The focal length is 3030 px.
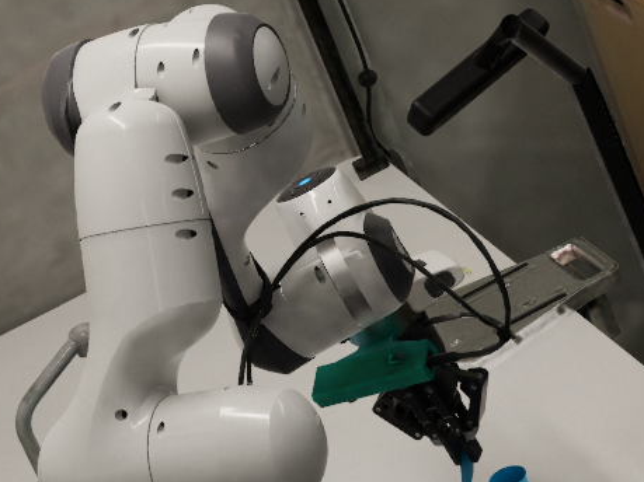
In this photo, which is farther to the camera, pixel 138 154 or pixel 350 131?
pixel 350 131

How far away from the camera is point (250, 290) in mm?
2842

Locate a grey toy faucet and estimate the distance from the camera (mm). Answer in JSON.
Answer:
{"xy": [73, 346], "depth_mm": 3261}

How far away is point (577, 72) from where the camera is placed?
2868 mm

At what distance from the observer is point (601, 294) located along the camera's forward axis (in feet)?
11.589

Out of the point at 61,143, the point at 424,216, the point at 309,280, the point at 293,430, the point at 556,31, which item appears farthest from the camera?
the point at 556,31

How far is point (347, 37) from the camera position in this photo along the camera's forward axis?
406.5 centimetres

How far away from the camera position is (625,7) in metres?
3.996

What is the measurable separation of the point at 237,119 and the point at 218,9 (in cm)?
16.7

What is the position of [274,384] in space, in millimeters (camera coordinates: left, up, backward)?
(57, -172, -3636)

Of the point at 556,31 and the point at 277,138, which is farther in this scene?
the point at 556,31

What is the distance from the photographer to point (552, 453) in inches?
128.73

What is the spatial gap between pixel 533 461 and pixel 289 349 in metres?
0.484

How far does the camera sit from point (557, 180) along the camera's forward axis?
4265 mm

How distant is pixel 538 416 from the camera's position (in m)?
3.347

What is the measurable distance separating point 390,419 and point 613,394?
34.4cm

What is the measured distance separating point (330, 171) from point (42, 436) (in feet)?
3.007

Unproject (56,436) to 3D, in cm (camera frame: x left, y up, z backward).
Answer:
(22.1, -16.3, -251.8)
